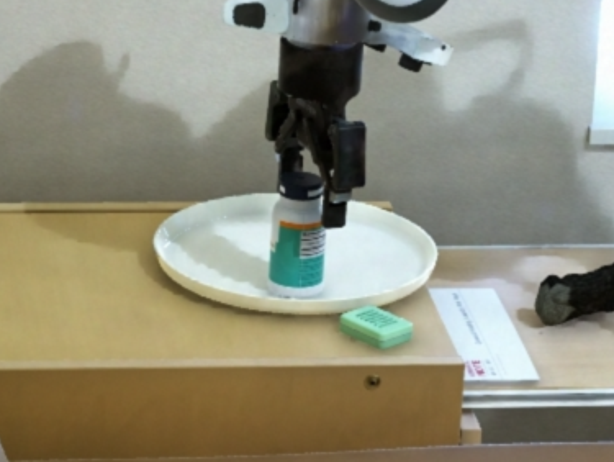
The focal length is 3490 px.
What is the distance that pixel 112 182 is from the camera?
3475mm

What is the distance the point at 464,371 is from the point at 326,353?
0.122 metres

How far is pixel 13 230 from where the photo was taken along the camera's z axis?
130.28 inches

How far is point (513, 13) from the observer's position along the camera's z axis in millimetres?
3473

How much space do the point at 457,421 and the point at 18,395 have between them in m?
0.389

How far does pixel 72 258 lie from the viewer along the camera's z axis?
3252 mm

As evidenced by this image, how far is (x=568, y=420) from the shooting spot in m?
3.647

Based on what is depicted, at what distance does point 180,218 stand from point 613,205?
0.502 metres

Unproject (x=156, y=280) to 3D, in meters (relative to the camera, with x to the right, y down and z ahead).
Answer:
(-0.139, 0.046, 3.211)

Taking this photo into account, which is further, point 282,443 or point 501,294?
point 501,294

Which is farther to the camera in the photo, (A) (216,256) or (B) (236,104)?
(B) (236,104)

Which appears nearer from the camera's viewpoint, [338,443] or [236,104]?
[338,443]

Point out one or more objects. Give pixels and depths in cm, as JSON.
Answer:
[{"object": "black sock", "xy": [613, 279], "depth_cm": 322.7}, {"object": "mint-green rounded block", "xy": [362, 328], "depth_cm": 309.7}]

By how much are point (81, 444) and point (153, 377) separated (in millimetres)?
87

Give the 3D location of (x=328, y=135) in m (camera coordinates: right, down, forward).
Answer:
(0.019, -0.085, 3.097)

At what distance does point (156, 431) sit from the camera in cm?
304.2

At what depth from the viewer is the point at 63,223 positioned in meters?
3.331

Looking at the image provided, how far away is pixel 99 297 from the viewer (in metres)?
3.168
